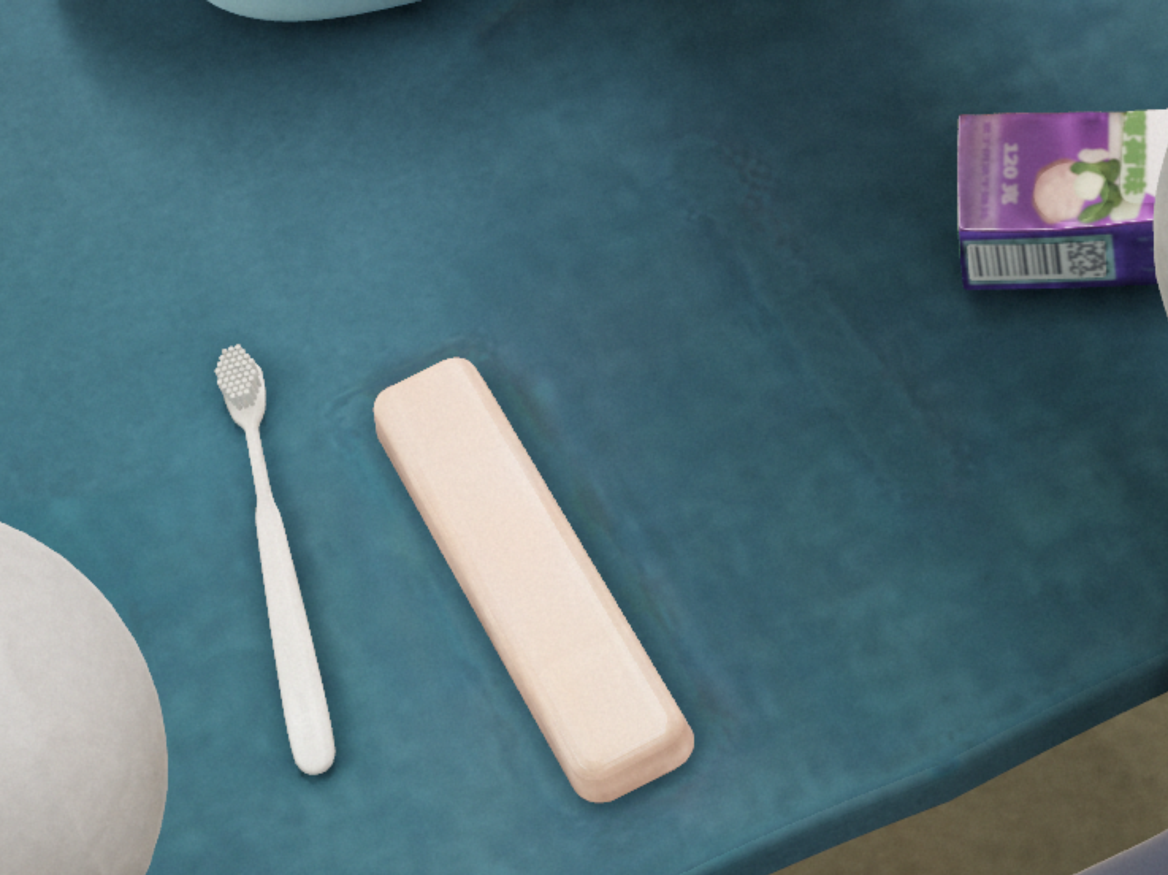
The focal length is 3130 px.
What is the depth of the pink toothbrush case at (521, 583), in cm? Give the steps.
Real size ≈ 4.5 cm
Opposite edges: (474, 610), (584, 548)
Apparent size = √((584 - 474)² + (610 - 548)²) = 126 px
Depth = focal length · real size / apparent size = 3130 · 4.5 / 126 = 111.8 cm
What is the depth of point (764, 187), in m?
1.20
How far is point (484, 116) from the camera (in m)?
1.25
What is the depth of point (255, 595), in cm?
113.0
